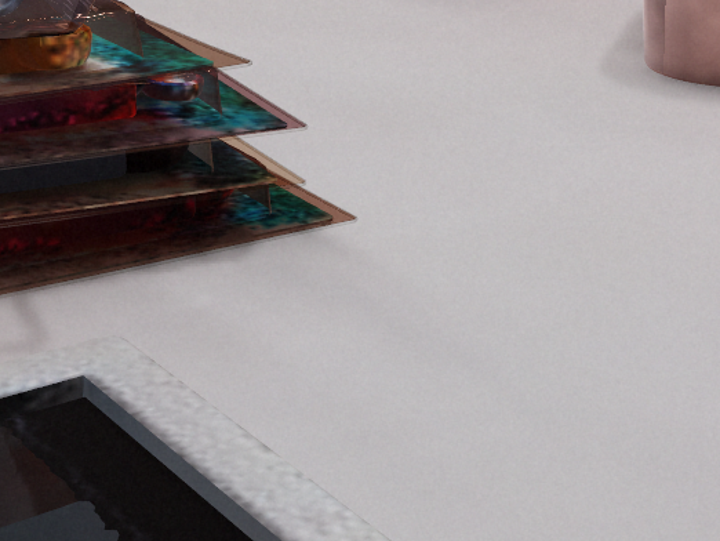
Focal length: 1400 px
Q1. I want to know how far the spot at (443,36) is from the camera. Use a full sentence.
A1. The camera sees the spot at (443,36) at a depth of 56.5 cm.

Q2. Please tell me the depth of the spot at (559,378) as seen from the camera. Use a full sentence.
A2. By my estimate, the spot at (559,378) is 28.7 cm from the camera.

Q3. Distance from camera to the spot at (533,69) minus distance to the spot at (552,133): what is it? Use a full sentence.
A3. The range offset of the spot at (533,69) beyond the spot at (552,133) is 7.5 cm.

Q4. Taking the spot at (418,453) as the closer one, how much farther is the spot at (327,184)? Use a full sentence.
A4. Depth-wise, the spot at (327,184) exceeds the spot at (418,453) by 13.4 cm.

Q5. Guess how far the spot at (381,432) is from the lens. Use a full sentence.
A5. The distance from the camera to the spot at (381,432) comes out to 26.4 cm.

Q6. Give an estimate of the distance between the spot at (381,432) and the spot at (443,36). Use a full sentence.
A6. The distance from the spot at (381,432) to the spot at (443,36) is 32.7 cm.

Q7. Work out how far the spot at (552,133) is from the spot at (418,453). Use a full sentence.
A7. The Euclidean distance from the spot at (552,133) to the spot at (418,453) measures 21.0 cm.

